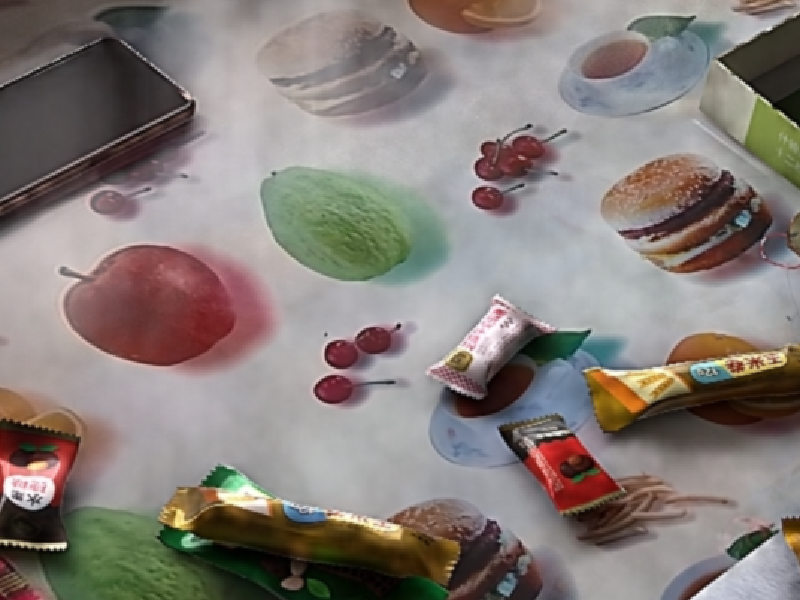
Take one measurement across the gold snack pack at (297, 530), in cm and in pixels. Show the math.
True span ≈ 14.1 cm
Edge pixels: (168, 504), (456, 563)
Span in the image = sqrt((456 - 168)^2 + (563 - 504)^2) = 294 px
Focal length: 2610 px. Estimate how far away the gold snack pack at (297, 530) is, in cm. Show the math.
Distance from the camera = focal length * true span / span in the image = 2610 * 14.1 / 294 = 125.2 cm
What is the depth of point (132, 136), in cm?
144.7
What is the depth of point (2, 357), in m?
1.33
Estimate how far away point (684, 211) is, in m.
1.51
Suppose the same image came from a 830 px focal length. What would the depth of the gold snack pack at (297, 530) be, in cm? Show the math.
Distance from the camera = focal length * true span / span in the image = 830 * 14.1 / 294 = 39.8 cm
